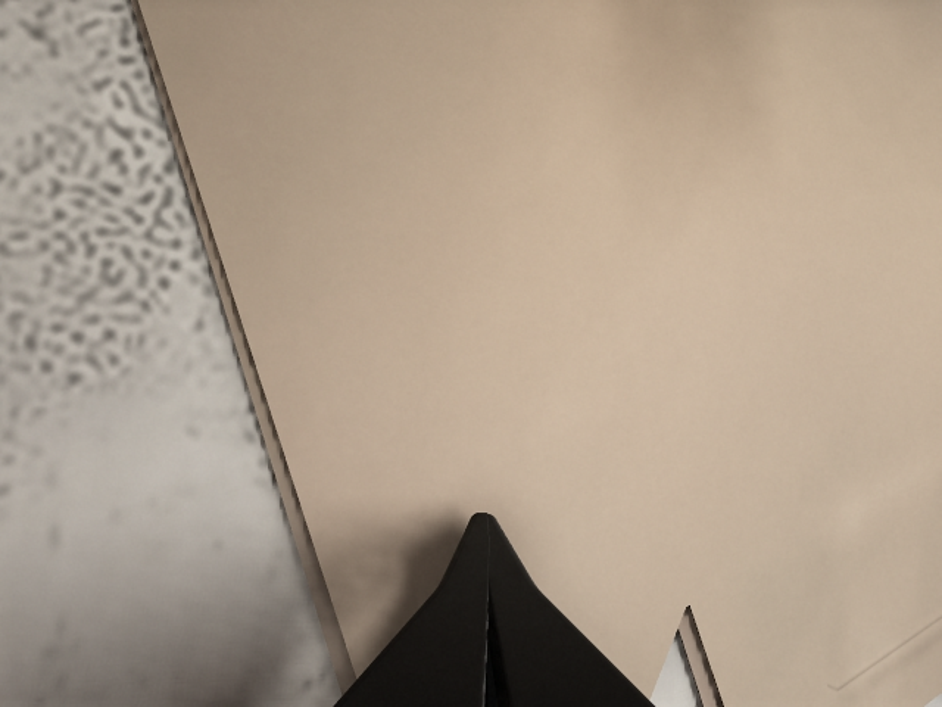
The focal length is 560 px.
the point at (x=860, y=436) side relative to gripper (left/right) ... Right
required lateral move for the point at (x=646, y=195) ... Right
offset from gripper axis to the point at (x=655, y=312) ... Right by 1.8 inches, then up by 1.4 inches
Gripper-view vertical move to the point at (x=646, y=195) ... Up
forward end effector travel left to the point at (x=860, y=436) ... 1.7 inches
